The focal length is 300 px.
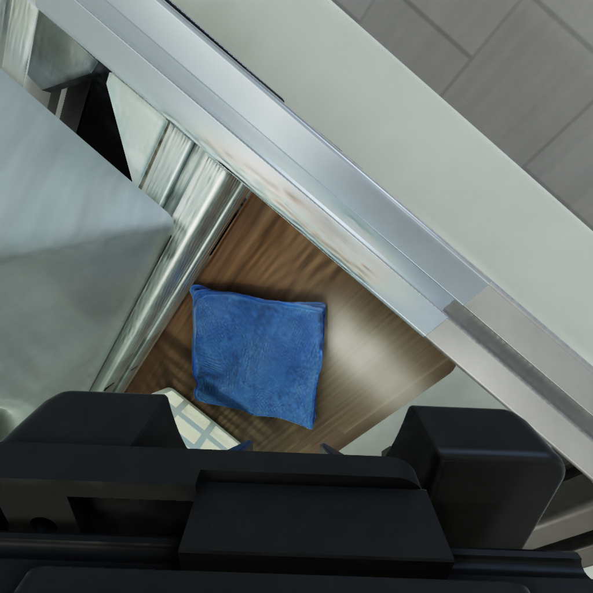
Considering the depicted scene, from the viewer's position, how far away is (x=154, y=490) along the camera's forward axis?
3.6cm

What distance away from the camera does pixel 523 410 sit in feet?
0.472

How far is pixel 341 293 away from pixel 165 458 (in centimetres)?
15.9

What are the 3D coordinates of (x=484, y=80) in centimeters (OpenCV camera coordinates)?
(50.4, -57.9, 79.1)

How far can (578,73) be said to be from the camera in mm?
738

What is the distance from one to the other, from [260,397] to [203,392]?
50 mm

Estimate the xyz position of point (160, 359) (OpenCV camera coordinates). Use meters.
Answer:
(-0.117, 0.054, 0.255)

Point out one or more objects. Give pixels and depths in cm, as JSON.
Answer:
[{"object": "blue cloth", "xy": [236, 352], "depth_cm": 22.0}]

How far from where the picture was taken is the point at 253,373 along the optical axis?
0.712ft

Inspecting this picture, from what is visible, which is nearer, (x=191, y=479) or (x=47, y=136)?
(x=191, y=479)

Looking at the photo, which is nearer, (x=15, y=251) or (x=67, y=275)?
(x=15, y=251)

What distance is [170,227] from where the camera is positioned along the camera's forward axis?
0.159 meters

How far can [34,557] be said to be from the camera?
0.035m

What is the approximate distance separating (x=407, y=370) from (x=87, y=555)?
0.615 feet

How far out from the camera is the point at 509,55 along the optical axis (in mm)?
762

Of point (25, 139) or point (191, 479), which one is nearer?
point (191, 479)

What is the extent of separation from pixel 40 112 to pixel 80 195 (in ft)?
0.235

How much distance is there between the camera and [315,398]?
218mm
